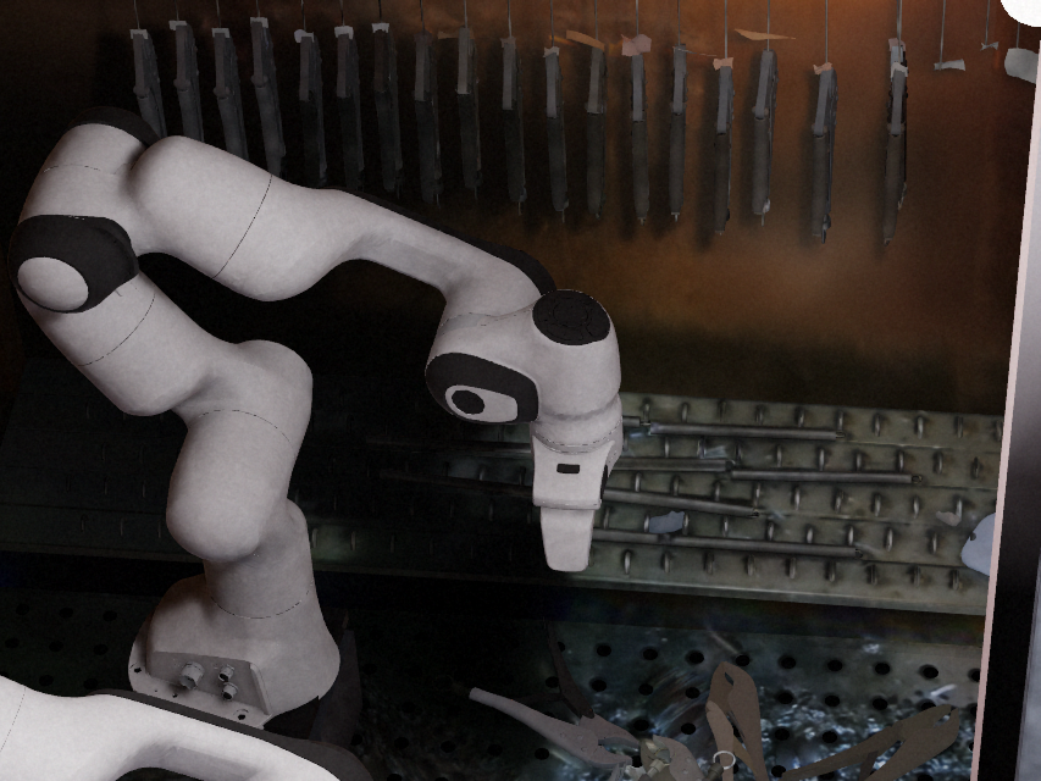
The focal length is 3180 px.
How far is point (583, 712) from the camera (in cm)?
346.7
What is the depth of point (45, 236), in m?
2.857
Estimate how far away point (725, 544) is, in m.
3.522
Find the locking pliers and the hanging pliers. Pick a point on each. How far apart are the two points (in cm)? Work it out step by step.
Locking pliers: at (735, 707), depth ≈ 345.8 cm
Hanging pliers: at (347, 78), depth ≈ 334.9 cm
Gap in the image plane ≈ 79.3 cm
Depth gap = 345.8 - 334.9 = 10.9 cm
Distance = √(gap in the image plane² + depth gap²) = √(79.3² + 10.9²) = 80.0 cm
